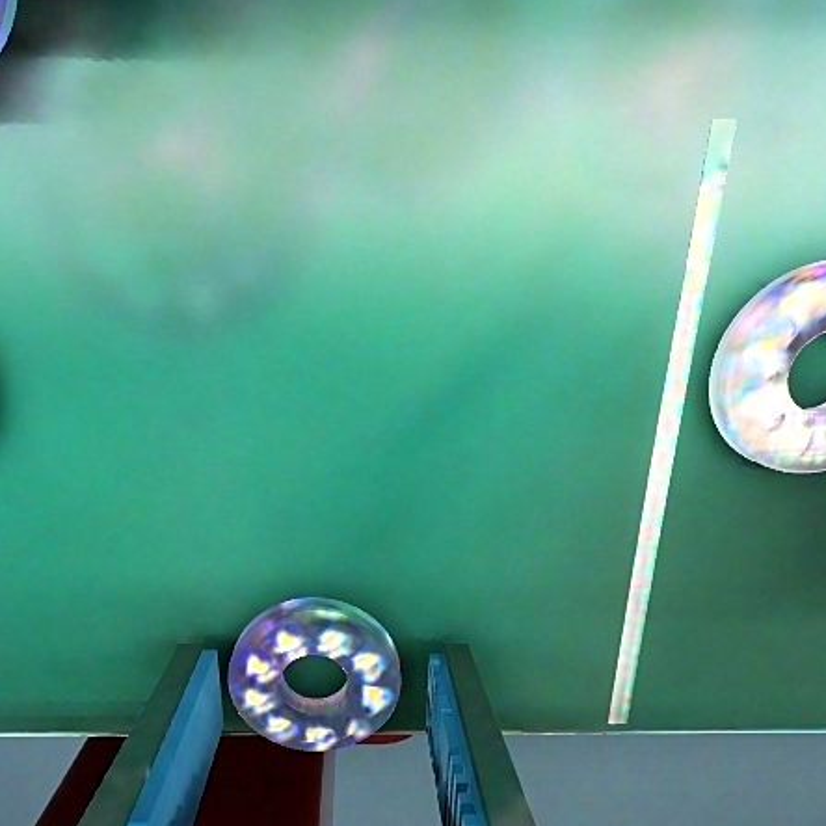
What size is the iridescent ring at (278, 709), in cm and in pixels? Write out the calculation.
Real size ≈ 4.0 cm
Edge pixels: (228, 674), (399, 674)
Apparent size = 399 - 228 = 171 px
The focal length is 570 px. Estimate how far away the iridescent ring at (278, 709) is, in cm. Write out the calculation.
Depth = focal length * real size / apparent size = 570 * 4.0 / 171 = 13.3 cm
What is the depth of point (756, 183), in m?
0.104
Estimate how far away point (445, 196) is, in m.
0.105
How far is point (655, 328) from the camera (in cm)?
11.3
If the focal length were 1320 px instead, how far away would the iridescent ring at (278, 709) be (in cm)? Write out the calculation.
Depth = focal length * real size / apparent size = 1320 * 4.0 / 171 = 30.9 cm
